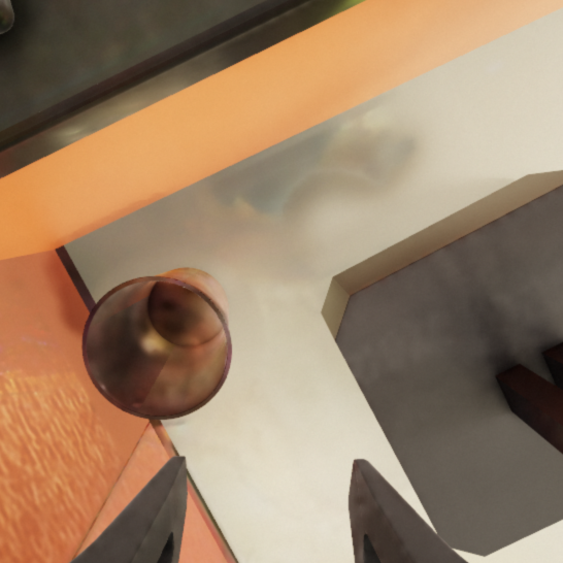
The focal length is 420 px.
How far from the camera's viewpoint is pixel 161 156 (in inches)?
19.78

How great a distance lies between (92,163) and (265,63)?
188 mm

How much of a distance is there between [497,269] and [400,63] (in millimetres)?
388

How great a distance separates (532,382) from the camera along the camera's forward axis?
72.2 cm

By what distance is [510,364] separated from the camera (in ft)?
2.575

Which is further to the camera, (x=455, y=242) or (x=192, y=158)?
(x=455, y=242)

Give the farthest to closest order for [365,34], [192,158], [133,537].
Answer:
[192,158], [365,34], [133,537]

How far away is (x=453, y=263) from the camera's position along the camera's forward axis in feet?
2.457

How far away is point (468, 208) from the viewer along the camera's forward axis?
0.911 metres

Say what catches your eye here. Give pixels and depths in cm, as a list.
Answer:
- dark brown container (188,354): 97.0 cm

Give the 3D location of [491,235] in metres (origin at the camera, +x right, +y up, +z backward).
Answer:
(0.366, 0.081, -0.742)

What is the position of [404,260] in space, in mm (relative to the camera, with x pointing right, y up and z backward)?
(228, 40, -788)

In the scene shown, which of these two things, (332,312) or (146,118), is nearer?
(146,118)

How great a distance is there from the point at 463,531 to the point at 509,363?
0.352 m

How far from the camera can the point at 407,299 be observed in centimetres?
75.8

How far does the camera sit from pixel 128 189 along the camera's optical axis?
60.7 centimetres

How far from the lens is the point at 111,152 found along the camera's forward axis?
1.298 ft

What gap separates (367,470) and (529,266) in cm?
78.9
